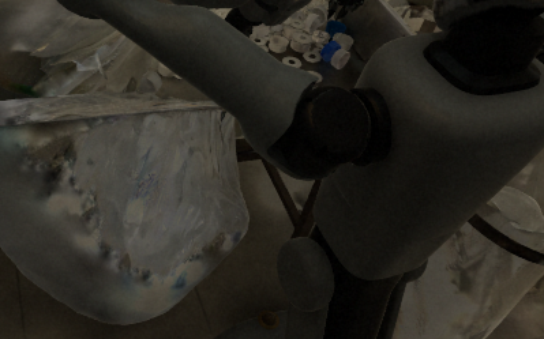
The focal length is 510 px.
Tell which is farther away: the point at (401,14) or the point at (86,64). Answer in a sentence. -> For the point at (401,14) versus the point at (86,64), the deeper object is the point at (401,14).
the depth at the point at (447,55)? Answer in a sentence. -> The point at (447,55) has a depth from the camera of 68.9 cm.
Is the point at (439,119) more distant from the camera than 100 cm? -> No.
